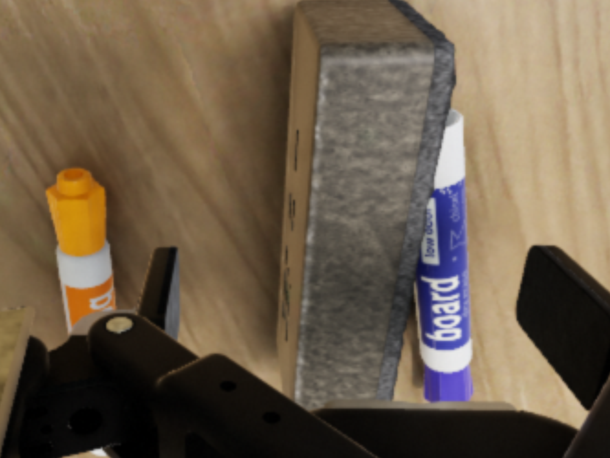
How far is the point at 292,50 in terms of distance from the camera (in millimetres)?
184

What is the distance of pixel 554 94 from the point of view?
0.202 m

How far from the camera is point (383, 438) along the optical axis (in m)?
0.094

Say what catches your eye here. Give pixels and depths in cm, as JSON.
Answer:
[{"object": "grey block", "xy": [352, 185], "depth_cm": 15.2}]

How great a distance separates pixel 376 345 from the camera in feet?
0.587

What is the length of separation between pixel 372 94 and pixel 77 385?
85 mm

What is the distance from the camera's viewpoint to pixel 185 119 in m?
0.191

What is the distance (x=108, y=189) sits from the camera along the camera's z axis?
0.199 meters

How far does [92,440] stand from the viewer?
11.0 centimetres

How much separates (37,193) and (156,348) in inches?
4.56

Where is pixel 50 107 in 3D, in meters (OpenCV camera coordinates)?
(-0.078, -0.037, 0.183)

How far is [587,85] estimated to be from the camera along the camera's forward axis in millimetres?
202

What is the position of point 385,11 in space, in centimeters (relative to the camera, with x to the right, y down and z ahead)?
(1.9, -5.4, 16.3)

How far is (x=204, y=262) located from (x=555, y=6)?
0.428 feet

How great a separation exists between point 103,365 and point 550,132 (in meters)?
0.159
